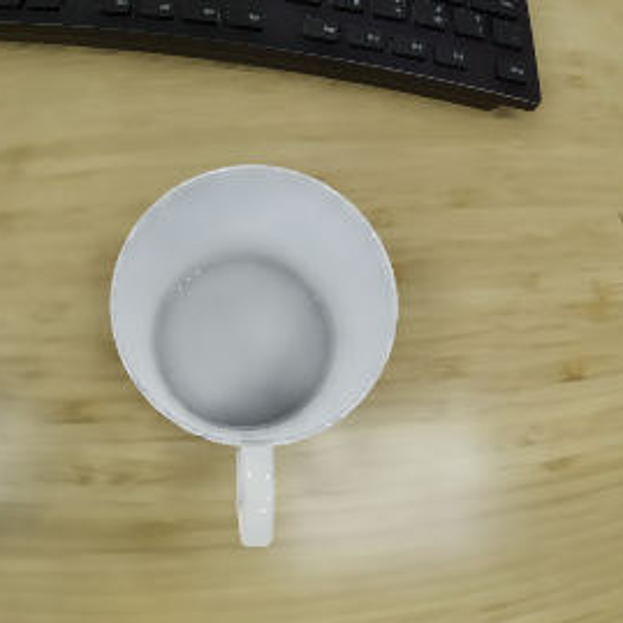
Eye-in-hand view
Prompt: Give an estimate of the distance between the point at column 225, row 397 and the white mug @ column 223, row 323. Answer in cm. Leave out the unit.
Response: 2.7

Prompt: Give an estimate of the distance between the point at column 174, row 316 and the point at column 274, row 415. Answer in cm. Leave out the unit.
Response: 5.1

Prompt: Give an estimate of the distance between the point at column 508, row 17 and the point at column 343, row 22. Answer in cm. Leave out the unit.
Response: 8.3

